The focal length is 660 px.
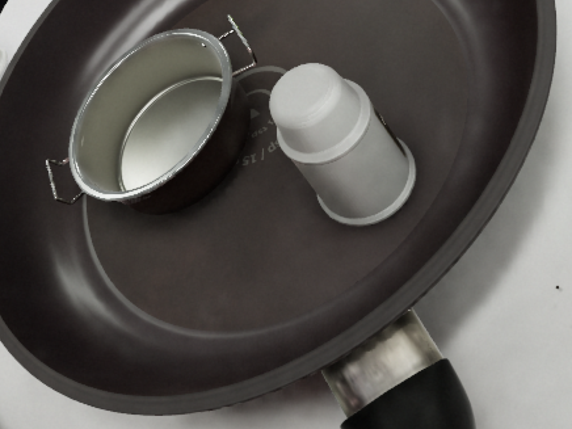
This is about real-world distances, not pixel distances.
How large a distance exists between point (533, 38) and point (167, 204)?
0.185 metres

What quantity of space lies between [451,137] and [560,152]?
1.91 inches

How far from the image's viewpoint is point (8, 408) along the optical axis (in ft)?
1.121

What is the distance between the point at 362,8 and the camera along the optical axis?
33.9 cm

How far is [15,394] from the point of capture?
343mm

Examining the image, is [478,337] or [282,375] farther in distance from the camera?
[478,337]

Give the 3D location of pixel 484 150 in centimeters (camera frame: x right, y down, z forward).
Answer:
(8.3, -2.8, 26.9)

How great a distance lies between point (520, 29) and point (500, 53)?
0.058ft

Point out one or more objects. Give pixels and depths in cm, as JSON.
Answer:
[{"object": "shaker", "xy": [362, 172], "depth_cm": 25.4}, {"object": "steel pot", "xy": [177, 116], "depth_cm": 36.2}]

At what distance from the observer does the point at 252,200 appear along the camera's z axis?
1.036 feet

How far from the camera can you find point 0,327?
28.7cm

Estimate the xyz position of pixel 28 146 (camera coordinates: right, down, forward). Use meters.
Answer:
(-0.156, -0.043, 0.379)

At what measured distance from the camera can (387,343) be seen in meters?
0.213

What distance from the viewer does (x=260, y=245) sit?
0.303m

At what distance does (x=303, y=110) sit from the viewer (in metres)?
0.230

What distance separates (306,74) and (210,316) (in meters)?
0.124
